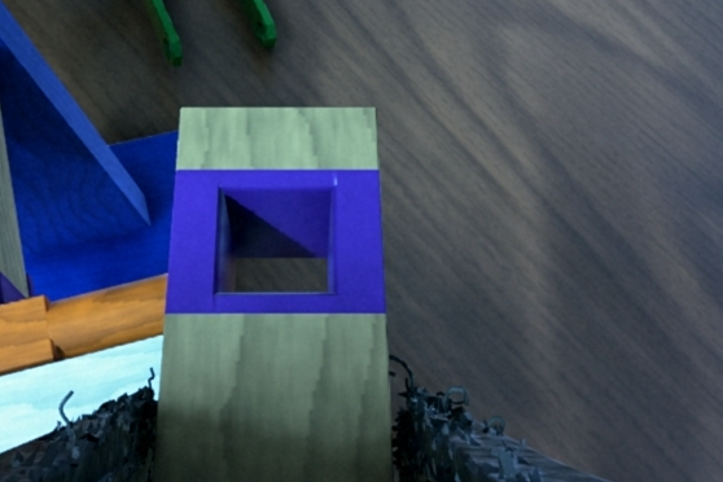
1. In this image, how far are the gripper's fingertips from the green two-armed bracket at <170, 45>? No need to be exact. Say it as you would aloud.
twenty-five centimetres
